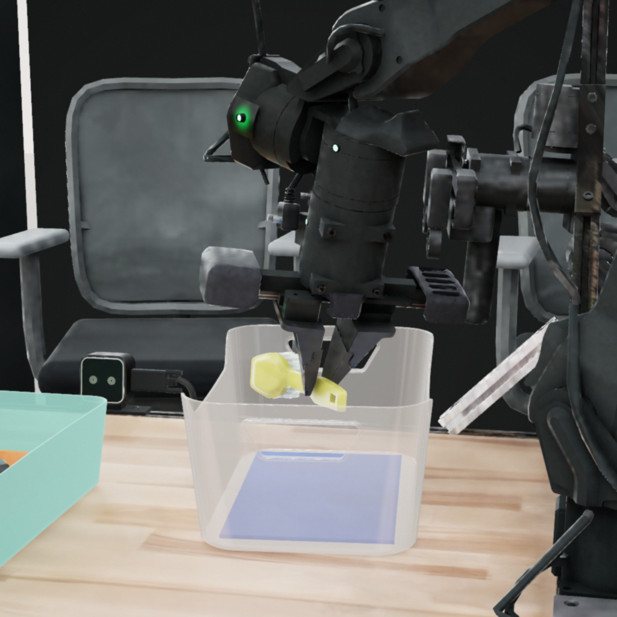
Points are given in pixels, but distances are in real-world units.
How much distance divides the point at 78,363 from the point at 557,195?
58.60 inches

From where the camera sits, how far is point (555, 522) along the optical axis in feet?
2.443

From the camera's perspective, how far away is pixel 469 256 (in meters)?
1.344

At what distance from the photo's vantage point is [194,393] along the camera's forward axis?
119.4 centimetres

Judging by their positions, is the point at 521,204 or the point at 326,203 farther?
the point at 521,204

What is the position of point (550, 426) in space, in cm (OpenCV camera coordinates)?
(13.6, 6.6, 71.8)

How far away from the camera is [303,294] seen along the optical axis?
2.828ft

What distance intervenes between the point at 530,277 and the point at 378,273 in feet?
6.369

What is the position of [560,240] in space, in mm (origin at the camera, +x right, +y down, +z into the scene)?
(544, -147, 2766)

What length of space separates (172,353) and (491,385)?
1.602m

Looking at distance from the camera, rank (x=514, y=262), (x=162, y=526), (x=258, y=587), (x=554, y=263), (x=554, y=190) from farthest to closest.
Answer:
(x=514, y=262), (x=554, y=190), (x=162, y=526), (x=258, y=587), (x=554, y=263)

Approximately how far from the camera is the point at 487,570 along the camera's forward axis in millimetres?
830

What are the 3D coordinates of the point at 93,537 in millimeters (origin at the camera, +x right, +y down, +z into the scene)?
(-150, 159, 890)

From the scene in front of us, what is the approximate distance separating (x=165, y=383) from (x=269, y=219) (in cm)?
32.0

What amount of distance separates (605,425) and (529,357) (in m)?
0.403

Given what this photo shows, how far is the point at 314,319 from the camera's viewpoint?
868 millimetres

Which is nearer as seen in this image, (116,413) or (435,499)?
(435,499)

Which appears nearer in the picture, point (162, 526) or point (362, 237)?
point (362, 237)

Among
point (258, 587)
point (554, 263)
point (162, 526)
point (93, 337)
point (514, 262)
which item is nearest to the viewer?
point (554, 263)

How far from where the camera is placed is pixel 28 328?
2773 mm

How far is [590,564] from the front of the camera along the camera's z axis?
73.4 centimetres

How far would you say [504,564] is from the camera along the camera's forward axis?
2.758 feet

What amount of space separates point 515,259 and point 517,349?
1.287 m
